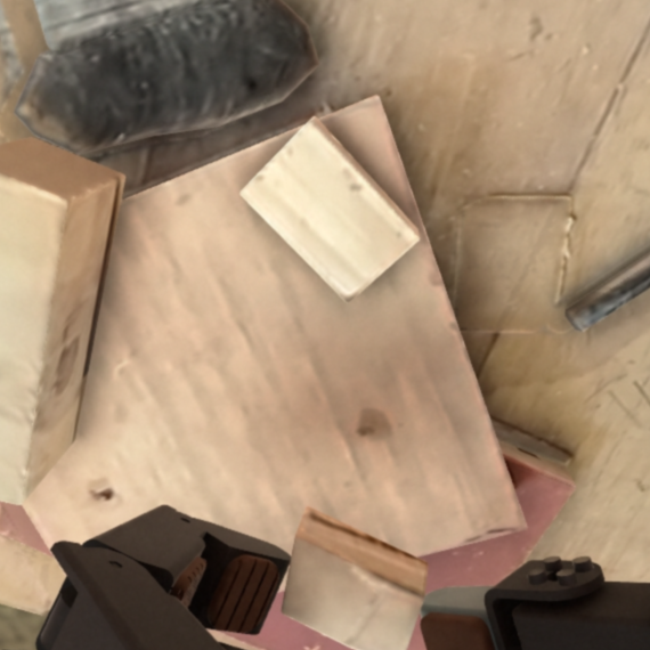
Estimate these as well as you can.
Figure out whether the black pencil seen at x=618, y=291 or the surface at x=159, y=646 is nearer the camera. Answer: the surface at x=159, y=646
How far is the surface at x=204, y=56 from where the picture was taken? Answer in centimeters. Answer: 17.0 centimeters
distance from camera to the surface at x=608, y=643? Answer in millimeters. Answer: 124 millimeters
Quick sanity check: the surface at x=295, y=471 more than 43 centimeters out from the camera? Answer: no
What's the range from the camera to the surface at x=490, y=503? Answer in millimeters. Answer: 193 millimeters
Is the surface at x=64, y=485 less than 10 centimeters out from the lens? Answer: no
